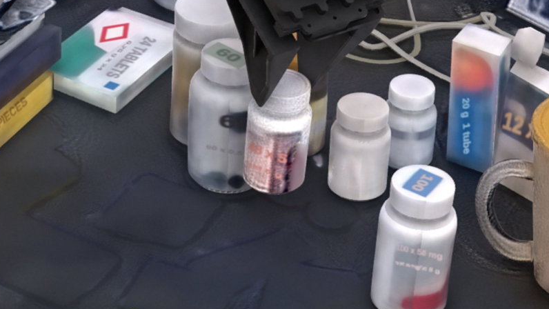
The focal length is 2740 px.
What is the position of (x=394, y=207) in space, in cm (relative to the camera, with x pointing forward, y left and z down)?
(173.3, -7.6, 3.3)

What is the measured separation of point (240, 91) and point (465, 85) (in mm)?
159

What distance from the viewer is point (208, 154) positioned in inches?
73.15

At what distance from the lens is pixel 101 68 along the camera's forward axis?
197.1 centimetres

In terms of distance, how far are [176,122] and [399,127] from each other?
0.157 m

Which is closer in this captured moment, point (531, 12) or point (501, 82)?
point (501, 82)

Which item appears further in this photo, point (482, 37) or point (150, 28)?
point (150, 28)

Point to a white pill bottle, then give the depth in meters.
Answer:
(420, 291), 1.751 meters

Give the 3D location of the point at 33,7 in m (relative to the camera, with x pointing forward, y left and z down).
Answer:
(1.877, 0.165, -0.101)

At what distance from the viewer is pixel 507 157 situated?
1.888m

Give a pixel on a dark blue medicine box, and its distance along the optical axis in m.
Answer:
(17, 65), 1.902 m

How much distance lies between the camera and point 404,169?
1.744m

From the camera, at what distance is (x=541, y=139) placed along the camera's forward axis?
173.0cm

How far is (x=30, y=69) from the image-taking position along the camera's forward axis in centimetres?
192.1

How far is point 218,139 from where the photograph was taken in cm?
184.9

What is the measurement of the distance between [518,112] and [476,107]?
3.3 cm

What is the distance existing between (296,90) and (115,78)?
0.218 m

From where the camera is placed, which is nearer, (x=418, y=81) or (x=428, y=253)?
(x=428, y=253)

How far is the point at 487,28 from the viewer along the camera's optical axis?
6.790ft
